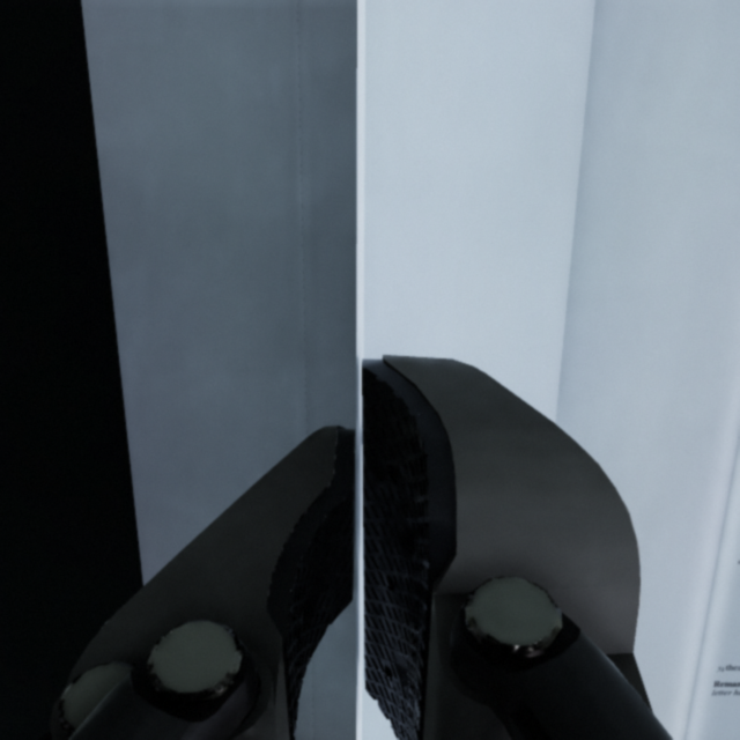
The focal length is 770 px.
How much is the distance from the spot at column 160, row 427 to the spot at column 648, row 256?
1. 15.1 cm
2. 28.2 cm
1
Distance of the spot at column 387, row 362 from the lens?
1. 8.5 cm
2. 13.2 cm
1
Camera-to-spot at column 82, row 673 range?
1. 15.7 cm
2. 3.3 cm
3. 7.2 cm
3
